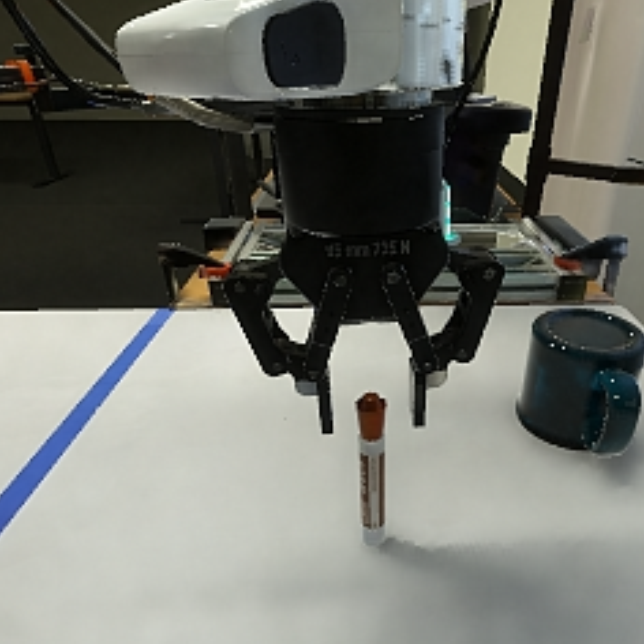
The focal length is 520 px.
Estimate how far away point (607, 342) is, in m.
0.429
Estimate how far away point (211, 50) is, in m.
0.143
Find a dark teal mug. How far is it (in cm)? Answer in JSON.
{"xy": [579, 375], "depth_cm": 41.3}
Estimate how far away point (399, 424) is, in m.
0.476
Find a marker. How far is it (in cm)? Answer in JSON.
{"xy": [369, 484], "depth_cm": 32.9}
